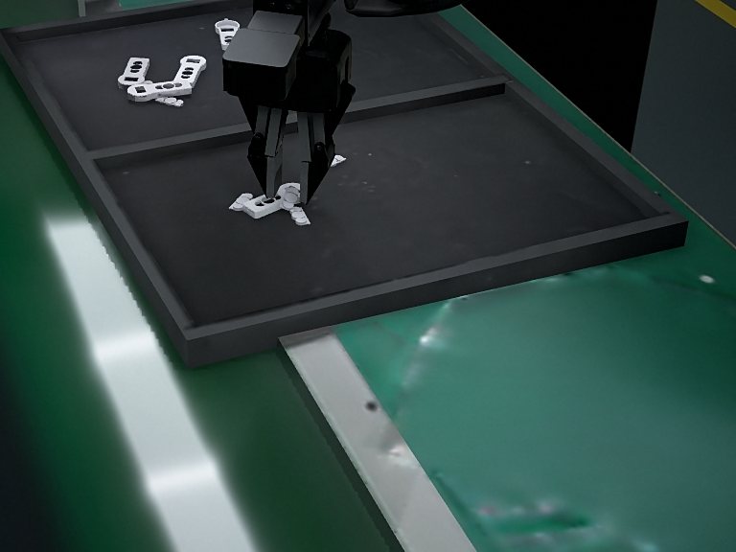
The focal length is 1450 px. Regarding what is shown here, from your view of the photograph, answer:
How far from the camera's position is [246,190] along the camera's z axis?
3.932 feet

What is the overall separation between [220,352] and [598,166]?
400 millimetres

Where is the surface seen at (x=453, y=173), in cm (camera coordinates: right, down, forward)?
(7.3, -8.7, 123.3)

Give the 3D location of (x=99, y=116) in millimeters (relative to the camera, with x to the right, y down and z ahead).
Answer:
(-241, -143, 1297)

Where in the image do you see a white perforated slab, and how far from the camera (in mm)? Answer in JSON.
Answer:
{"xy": [161, 89], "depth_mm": 1325}

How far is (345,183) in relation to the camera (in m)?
1.21

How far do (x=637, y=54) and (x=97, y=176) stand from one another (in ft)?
2.38

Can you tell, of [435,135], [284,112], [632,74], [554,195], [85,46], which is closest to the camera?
[284,112]

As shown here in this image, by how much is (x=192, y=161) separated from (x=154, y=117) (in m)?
0.09

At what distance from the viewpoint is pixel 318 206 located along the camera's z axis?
3.874 ft

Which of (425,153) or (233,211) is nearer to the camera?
(233,211)

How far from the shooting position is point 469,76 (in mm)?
1392

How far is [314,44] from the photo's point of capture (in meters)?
1.08

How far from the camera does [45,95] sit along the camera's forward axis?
1303 mm

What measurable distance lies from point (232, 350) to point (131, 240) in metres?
0.14

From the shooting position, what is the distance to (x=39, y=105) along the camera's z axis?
4.289 feet

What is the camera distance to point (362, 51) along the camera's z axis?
143.0cm

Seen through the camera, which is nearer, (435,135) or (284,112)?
(284,112)
